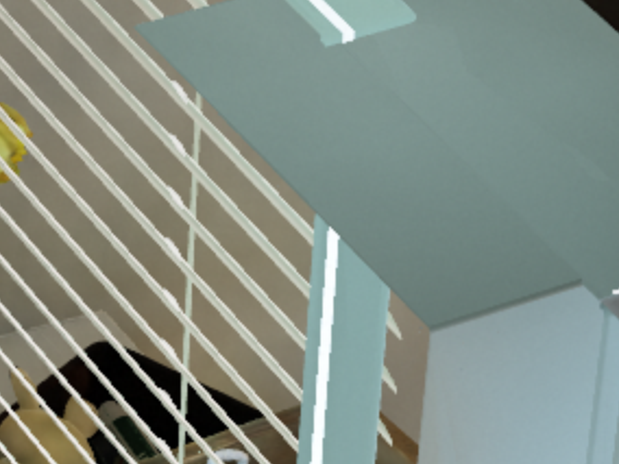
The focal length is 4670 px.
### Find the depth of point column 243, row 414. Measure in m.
2.49

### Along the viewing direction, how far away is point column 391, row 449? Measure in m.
2.17

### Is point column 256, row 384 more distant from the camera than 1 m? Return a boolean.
true

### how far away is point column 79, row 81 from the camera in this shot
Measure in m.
2.54

